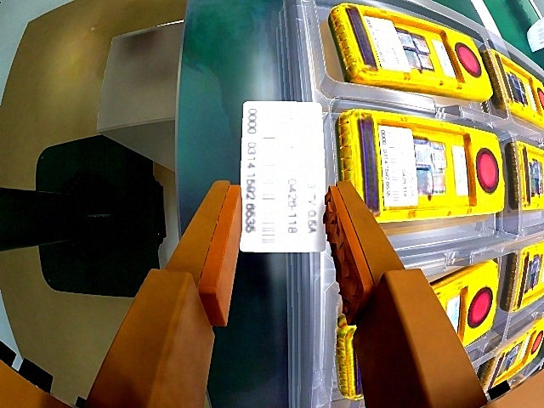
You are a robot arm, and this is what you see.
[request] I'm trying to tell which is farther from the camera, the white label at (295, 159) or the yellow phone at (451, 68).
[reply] The yellow phone
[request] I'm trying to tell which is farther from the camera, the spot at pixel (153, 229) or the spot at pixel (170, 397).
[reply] The spot at pixel (153, 229)
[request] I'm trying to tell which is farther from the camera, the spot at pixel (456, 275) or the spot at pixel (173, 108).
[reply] The spot at pixel (173, 108)
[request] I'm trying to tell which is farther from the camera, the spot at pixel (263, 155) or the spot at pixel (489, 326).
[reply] The spot at pixel (489, 326)
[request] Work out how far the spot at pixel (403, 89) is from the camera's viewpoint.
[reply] 13.6cm
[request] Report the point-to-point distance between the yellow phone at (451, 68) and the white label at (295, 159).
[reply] 17.1cm
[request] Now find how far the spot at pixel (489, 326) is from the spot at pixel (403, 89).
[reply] 19.4cm
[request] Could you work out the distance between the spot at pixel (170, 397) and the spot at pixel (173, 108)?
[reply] 41.4cm
